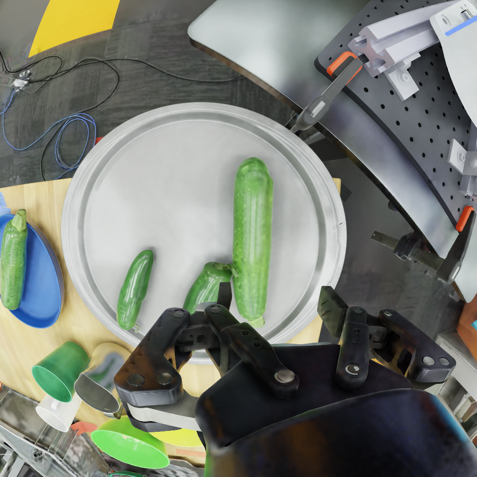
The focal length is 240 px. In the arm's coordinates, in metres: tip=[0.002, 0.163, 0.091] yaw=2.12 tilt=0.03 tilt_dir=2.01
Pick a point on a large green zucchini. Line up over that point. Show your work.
Large green zucchini: pixel (247, 223)
Spot straight below the gripper: (262, 262)
Gap right in the image ≈ -0.017 m
Gap up in the image ≈ 0.039 m
Image right, in the arm's axes = (cos(yaw), sin(yaw)) = (cos(2.12), sin(2.12)) = (-0.522, 0.853)
Image up, in the arm's axes = (-sin(yaw), cos(yaw)) = (-0.853, -0.522)
Move = gap right · image right + gap up · image up = -0.017 · (-0.522, 0.853) + 0.039 · (-0.853, -0.522) = (-0.024, -0.035) m
New position = tip + move = (0.002, 0.163) + (-0.024, -0.035) = (-0.022, 0.128) m
Distance to move = √((-0.024)² + (-0.035)²) = 0.042 m
Already lined up (within 0.02 m)? 0.042 ≥ 0.02, so no
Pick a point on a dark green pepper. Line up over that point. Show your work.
Dark green pepper: pixel (141, 269)
Spot straight below the gripper: (262, 262)
Gap right in the image ≈ -0.130 m
Gap up in the image ≈ -0.020 m
Image right, in the arm's axes = (cos(yaw), sin(yaw)) = (cos(2.12), sin(2.12)) = (-0.522, 0.853)
Image up, in the arm's axes = (-sin(yaw), cos(yaw)) = (-0.853, -0.522)
Move = gap right · image right + gap up · image up = -0.130 · (-0.522, 0.853) + (-0.020) · (-0.853, -0.522) = (0.085, -0.100) m
New position = tip + move = (0.002, 0.163) + (0.085, -0.100) = (0.087, 0.063) m
Distance to move = √(0.085² + (-0.100)²) = 0.131 m
Already lined up (within 0.02 m)? 0.131 ≥ 0.02, so no
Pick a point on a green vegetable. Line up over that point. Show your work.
Green vegetable: pixel (15, 246)
Spot straight below the gripper: (262, 262)
Gap right in the image ≈ -0.315 m
Gap up in the image ≈ 0.001 m
Image right, in the arm's axes = (cos(yaw), sin(yaw)) = (cos(2.12), sin(2.12)) = (-0.522, 0.853)
Image up, in the arm's axes = (-sin(yaw), cos(yaw)) = (-0.853, -0.522)
Move = gap right · image right + gap up · image up = -0.315 · (-0.522, 0.853) + 0.001 · (-0.853, -0.522) = (0.164, -0.269) m
New position = tip + move = (0.002, 0.163) + (0.164, -0.269) = (0.166, -0.106) m
Distance to move = √(0.164² + (-0.269)²) = 0.315 m
Already lined up (within 0.02 m)? 0.315 ≥ 0.02, so no
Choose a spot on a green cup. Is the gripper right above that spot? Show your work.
Green cup: pixel (56, 371)
Spot straight below the gripper: (262, 262)
Gap right in the image ≈ -0.268 m
Gap up in the image ≈ -0.168 m
Image right, in the arm's axes = (cos(yaw), sin(yaw)) = (cos(2.12), sin(2.12)) = (-0.522, 0.853)
Image up, in the arm's axes = (-sin(yaw), cos(yaw)) = (-0.853, -0.522)
Move = gap right · image right + gap up · image up = -0.268 · (-0.522, 0.853) + (-0.168) · (-0.853, -0.522) = (0.283, -0.141) m
New position = tip + move = (0.002, 0.163) + (0.283, -0.141) = (0.285, 0.022) m
Distance to move = √(0.283² + (-0.141)²) = 0.316 m
Lined up (within 0.02 m)? 0.316 ≥ 0.02, so no
